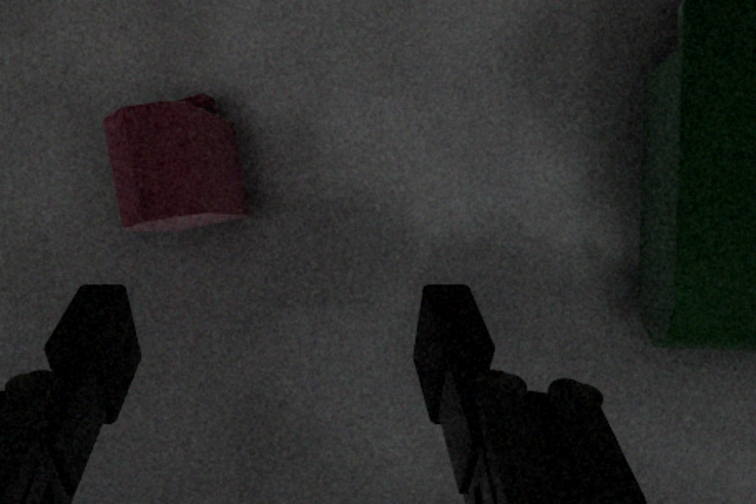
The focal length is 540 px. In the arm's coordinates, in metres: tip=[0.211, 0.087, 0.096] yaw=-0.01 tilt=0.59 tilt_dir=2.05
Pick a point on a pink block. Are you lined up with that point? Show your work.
Pink block: at (170, 160)
Going straight down, the gripper lands at: (347, 294)
Gap right in the image ≈ -0.037 m
Gap up in the image ≈ 0.037 m
Image right, in the arm's axes = (cos(yaw), sin(yaw)) = (cos(-0.01), sin(-0.01)) = (1.000, -0.010)
Image up, in the arm's axes = (-sin(yaw), cos(yaw)) = (0.010, 1.000)
Move = gap right · image right + gap up · image up = -0.037 · (1.000, -0.010) + 0.037 · (0.010, 1.000) = (-0.037, 0.037) m
Target = tip + move = (0.211, 0.087) + (-0.037, 0.037) = (0.174, 0.124) m
Length of the move = √((-0.037)² + 0.037²) = 0.052 m
Lined up (within 0.02 m)? 0.052 ≥ 0.02, so no
